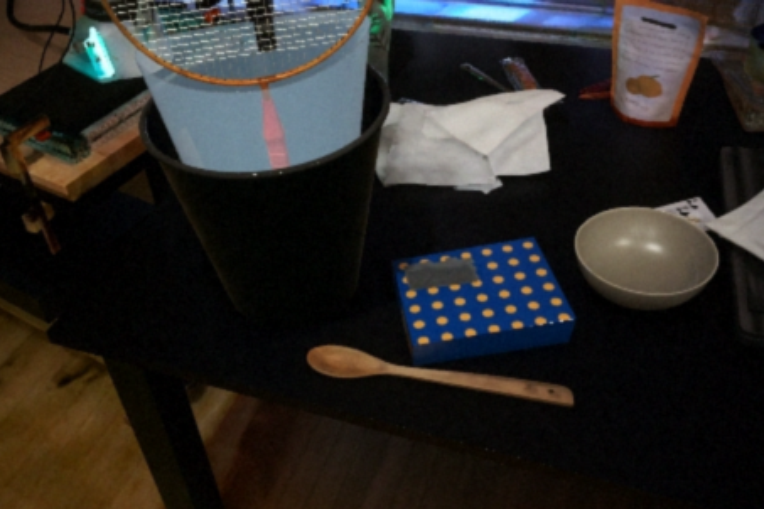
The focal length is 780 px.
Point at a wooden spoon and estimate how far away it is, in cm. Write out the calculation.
Location: (361, 366)
Edges: (306, 357), (569, 390)
Span in the image = sqrt((569 - 306)^2 + (390 - 357)^2) = 265 px
Real span ≈ 30.3 cm
Distance from the camera = focal length * real span / span in the image = 780 * 30.3 / 265 = 89.2 cm
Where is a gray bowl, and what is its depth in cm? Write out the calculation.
Location: (663, 253)
Edges: (576, 258), (718, 258)
Span in the image = 718 - 576 = 142 px
Real span ≈ 16.6 cm
Distance from the camera = focal length * real span / span in the image = 780 * 16.6 / 142 = 91.2 cm
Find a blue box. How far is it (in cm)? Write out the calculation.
Location: (511, 317)
Edges: (401, 314), (559, 287)
Span in the image = sqrt((559 - 401)^2 + (314 - 287)^2) = 160 px
Real span ≈ 19.4 cm
Distance from the camera = focal length * real span / span in the image = 780 * 19.4 / 160 = 94.6 cm
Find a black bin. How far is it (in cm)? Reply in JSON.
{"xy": [257, 246], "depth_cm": 86.1}
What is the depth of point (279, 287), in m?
0.917
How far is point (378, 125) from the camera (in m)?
0.817
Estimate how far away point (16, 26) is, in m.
1.747
